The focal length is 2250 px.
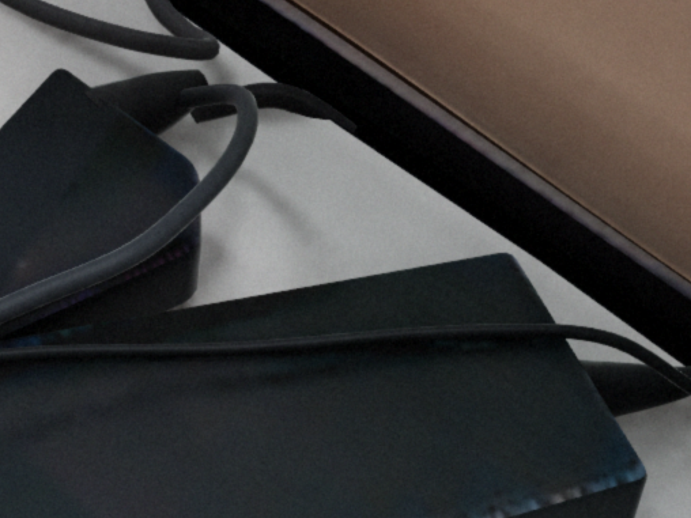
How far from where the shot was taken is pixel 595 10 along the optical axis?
2.413ft

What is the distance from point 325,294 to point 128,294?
2.13 inches

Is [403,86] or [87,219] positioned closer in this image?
[87,219]

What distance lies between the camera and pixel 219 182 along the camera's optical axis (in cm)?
60.9

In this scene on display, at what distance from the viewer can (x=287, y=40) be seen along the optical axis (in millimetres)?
707

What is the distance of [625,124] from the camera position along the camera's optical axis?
694 millimetres

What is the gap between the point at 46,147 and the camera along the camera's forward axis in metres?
0.64

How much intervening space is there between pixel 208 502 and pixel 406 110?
0.18 meters

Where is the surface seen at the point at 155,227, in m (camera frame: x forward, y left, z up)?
(0.593, 0.050, 0.008)

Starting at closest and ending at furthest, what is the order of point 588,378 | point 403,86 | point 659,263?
point 588,378 → point 659,263 → point 403,86

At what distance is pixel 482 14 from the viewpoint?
2.375ft

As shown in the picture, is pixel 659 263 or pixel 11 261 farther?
pixel 659 263

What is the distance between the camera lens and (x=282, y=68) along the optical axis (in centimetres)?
74.3

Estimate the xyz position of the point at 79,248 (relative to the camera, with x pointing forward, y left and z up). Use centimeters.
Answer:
(61.2, 7.2, 0.3)

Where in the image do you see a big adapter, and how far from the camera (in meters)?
[354, 517], 0.547 meters

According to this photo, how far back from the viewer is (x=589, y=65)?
2.340 ft

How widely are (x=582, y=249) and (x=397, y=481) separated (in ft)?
0.42
